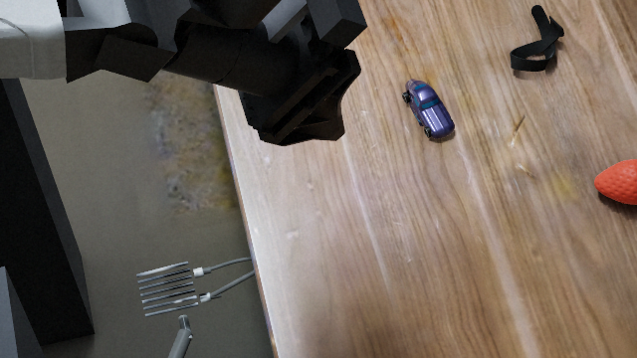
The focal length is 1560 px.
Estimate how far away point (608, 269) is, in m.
1.408
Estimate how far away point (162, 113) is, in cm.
255.9
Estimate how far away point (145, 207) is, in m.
2.466
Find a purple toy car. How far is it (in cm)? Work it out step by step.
Location: (421, 91)
Edge pixels: (415, 116), (440, 100)
Size in pixels = √((440 − 415)² + (116 − 100)²) = 30 px
Real size ≈ 2.9 cm
Distance from the camera = focal length × real size / size in pixels = 1560 × 2.9 / 30 = 150.8 cm
